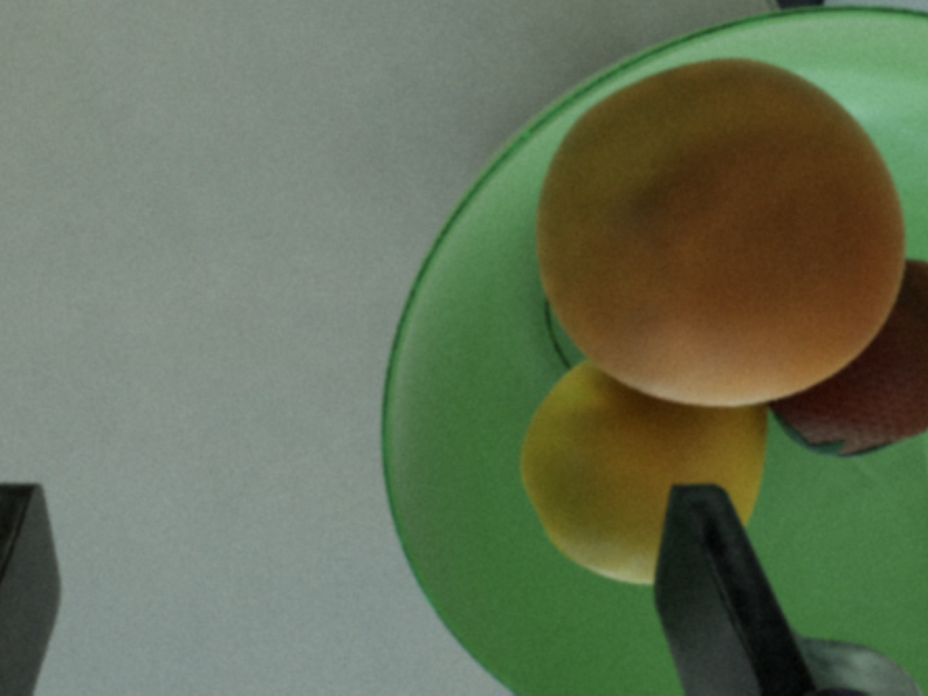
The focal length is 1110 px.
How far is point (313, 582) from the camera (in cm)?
31.5
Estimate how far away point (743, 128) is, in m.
0.20
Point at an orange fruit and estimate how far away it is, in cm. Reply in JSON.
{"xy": [712, 294], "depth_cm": 19.7}
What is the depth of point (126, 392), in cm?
29.7
